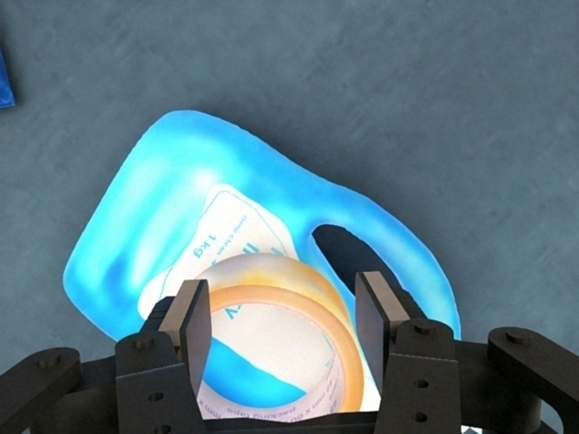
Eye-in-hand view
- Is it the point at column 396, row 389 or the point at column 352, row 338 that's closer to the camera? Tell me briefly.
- I'd say the point at column 396, row 389.
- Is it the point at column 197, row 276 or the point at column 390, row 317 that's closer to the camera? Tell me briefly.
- I'd say the point at column 390, row 317.
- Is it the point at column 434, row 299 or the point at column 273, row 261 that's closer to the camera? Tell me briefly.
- I'd say the point at column 273, row 261.
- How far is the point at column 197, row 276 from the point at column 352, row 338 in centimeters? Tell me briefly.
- Best guess: 8 cm.
